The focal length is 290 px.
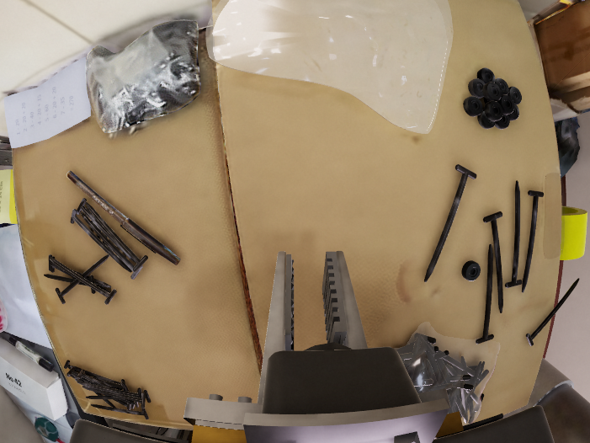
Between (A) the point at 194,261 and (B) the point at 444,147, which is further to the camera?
(A) the point at 194,261

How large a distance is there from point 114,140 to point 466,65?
0.312 meters

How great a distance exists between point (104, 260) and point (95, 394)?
0.207 metres

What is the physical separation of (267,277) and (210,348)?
0.122 metres

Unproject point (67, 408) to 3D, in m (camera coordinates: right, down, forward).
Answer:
(-0.480, 0.389, 0.380)

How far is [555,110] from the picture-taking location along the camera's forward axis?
29.48 inches

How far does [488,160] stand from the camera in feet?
0.604

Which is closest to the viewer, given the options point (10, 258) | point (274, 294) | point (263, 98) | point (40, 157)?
point (274, 294)

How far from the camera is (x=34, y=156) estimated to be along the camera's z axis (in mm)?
226

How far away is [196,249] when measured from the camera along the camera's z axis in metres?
0.245

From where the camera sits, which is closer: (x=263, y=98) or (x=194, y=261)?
(x=263, y=98)

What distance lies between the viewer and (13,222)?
325 millimetres

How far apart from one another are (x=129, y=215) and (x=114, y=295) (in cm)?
8.3

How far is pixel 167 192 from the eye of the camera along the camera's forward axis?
0.237m

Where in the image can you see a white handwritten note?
(33, 107)

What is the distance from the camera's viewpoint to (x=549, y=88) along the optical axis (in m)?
0.694

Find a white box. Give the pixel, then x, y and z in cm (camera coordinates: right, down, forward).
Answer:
(7, 366), at (-59.5, 29.4, 32.2)

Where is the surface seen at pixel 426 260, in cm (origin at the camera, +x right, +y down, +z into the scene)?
(9.6, 2.8, 19.5)

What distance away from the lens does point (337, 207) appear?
19.2 cm
